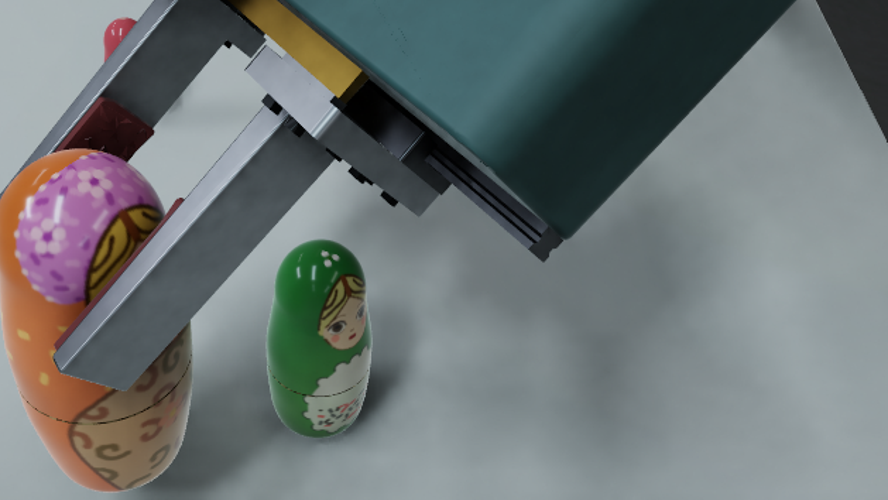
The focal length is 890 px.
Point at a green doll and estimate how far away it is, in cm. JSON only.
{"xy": [325, 280], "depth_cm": 23.7}
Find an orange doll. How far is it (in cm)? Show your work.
Pixel: (123, 466)
Endpoints: (45, 446), (188, 415)
Size in pixels = √((188 - 45)² + (446 - 415)²) = 146 px
True size ≈ 3.4 cm
Distance from the camera = focal length × true size / size in pixels = 890 × 3.4 / 146 = 20.7 cm
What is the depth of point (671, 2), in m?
0.127
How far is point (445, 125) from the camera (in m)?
0.128
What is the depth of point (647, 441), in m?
0.277
